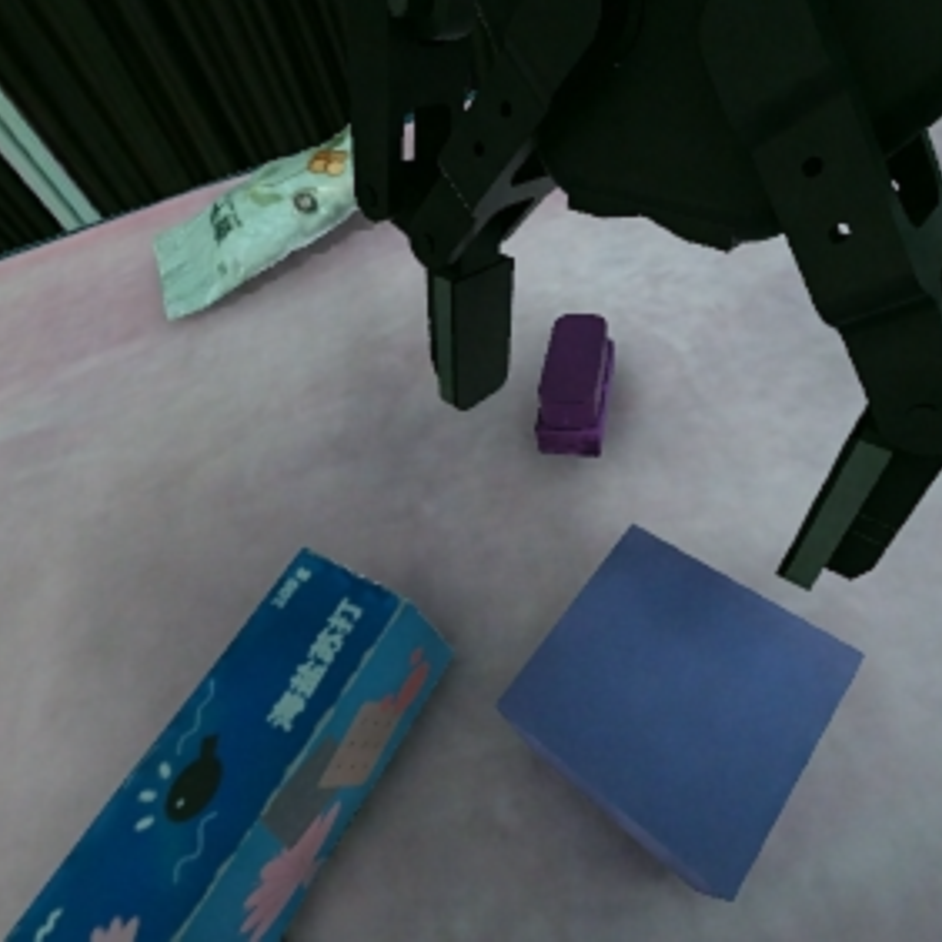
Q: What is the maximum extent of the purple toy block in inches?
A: 2.7 in or so.
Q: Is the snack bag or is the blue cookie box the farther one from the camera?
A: The snack bag is farther.
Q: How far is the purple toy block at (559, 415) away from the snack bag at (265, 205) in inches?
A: Around 10.8 in, point to point.
